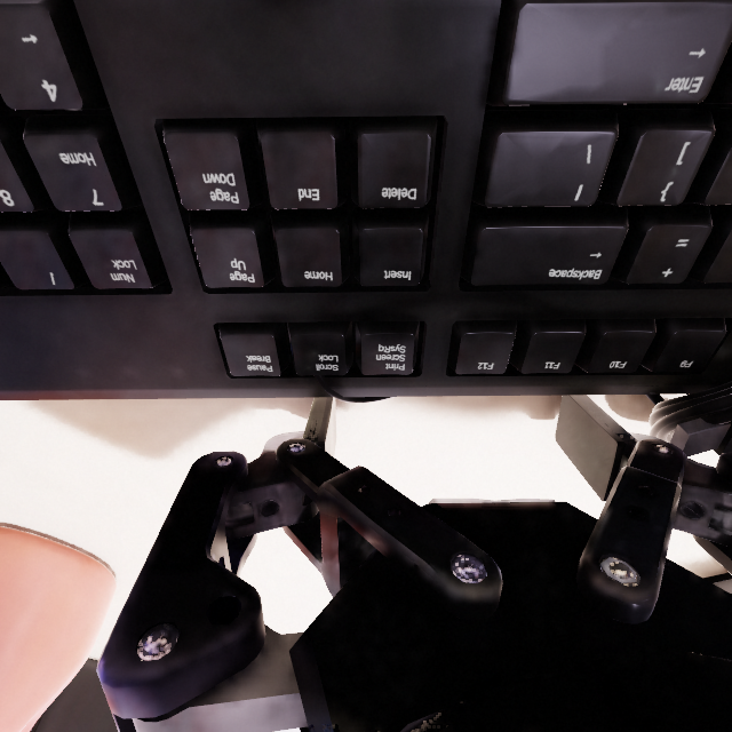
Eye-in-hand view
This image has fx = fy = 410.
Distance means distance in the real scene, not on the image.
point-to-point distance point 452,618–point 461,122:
9.2 cm.
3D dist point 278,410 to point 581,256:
11.8 cm.
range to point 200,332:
11.3 cm.
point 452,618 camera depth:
6.8 cm.
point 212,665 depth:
6.2 cm.
